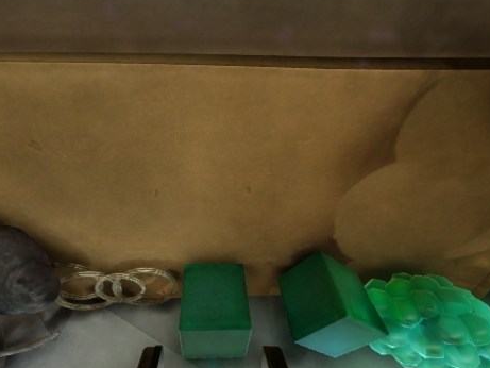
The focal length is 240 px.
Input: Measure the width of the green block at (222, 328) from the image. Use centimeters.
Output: 3.0 centimeters
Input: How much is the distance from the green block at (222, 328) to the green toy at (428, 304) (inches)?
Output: 3.4 inches
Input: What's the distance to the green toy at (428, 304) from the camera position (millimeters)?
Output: 100 millimeters
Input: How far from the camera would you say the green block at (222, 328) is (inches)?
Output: 3.8 inches
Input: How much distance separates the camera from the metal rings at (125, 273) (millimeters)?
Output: 119 millimeters
